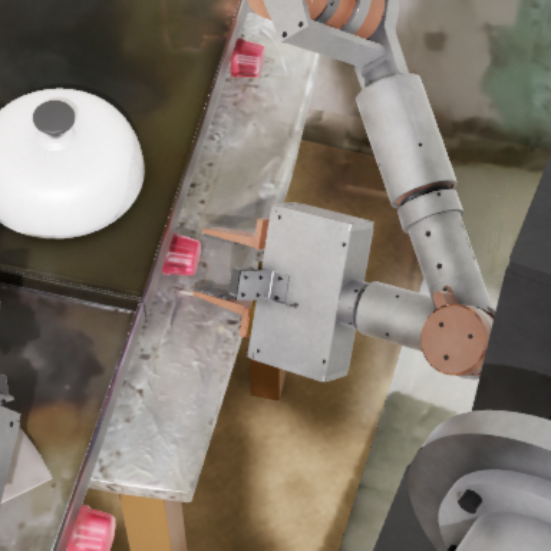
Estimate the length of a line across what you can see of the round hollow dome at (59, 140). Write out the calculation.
True size ≈ 14.8 cm
Edge pixels: (59, 88), (59, 237)
Apparent size = 237 − 88 = 149 px
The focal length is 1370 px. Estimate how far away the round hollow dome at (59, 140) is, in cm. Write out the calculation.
Depth = focal length × true size ÷ apparent size = 1370 × 14.8 ÷ 149 = 136.1 cm
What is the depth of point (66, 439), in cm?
115.5
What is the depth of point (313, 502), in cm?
200.0
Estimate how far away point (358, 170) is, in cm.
236.2
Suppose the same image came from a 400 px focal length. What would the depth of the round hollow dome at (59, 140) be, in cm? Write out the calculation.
Depth = focal length × true size ÷ apparent size = 400 × 14.8 ÷ 149 = 39.7 cm
